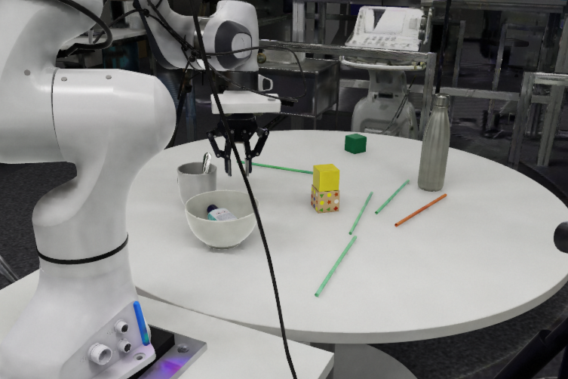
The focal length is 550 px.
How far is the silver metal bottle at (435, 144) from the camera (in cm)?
142.1
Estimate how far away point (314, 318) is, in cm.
91.1
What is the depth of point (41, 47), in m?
0.612
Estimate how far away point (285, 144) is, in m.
1.798
